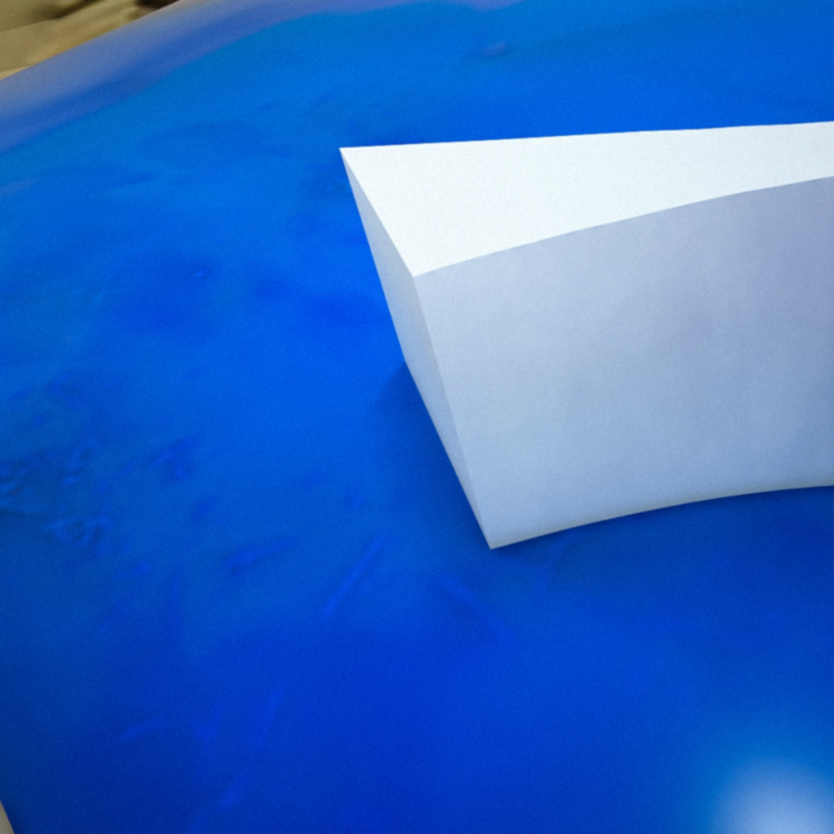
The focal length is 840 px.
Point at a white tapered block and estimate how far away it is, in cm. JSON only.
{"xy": [681, 344], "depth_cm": 25.7}
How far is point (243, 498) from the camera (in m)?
0.362
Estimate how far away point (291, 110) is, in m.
0.926
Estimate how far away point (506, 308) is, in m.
0.247
